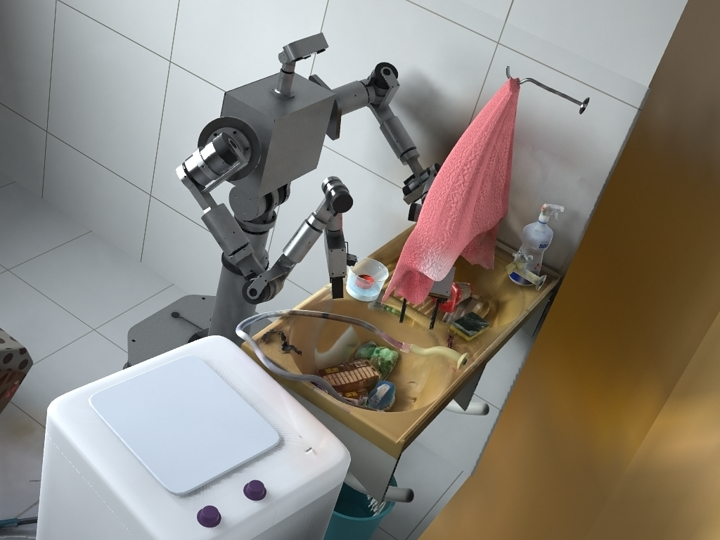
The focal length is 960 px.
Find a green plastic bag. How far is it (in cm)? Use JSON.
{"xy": [389, 356], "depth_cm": 264.1}
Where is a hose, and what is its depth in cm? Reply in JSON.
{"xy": [311, 377], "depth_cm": 229.5}
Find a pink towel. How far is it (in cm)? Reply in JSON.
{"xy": [480, 171], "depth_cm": 216.6}
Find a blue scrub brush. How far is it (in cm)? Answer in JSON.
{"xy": [380, 401], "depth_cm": 252.2}
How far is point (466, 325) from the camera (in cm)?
263.0
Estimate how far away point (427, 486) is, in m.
3.34
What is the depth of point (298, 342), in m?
2.53
